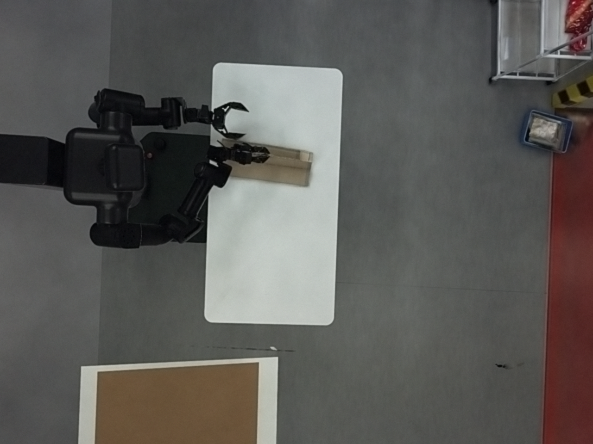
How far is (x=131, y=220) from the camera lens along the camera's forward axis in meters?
2.52

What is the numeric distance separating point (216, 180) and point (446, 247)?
1760 millimetres

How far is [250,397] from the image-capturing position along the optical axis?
2.88m

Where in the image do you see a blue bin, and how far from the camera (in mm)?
(534, 133), 2908 mm

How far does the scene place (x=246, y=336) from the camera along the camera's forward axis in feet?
9.45

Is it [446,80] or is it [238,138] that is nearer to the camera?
[238,138]

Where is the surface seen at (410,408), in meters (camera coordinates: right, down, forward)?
(0.735, 1.208, 2.942)

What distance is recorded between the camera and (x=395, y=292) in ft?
9.64

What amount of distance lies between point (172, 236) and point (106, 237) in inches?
12.25

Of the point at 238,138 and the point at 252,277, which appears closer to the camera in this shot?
the point at 238,138

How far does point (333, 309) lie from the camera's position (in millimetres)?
2120

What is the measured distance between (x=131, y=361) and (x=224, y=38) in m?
2.11

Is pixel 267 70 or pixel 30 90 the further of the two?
pixel 30 90

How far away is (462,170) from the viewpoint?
2964mm

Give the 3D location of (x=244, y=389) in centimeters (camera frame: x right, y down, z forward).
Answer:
(-32.6, 105.8, 287.6)

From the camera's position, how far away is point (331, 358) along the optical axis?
2.91 m

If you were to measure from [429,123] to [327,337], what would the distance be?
60.37 inches

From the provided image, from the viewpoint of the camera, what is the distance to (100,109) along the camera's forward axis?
1.50m
